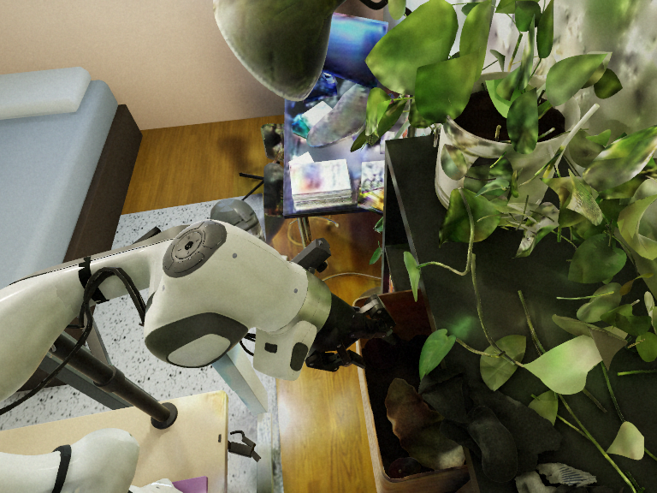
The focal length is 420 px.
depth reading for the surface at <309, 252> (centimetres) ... 57.2
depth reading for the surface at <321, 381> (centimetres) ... 214.6
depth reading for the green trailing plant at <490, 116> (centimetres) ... 73.3
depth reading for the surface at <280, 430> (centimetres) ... 202.4
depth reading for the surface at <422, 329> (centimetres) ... 93.7
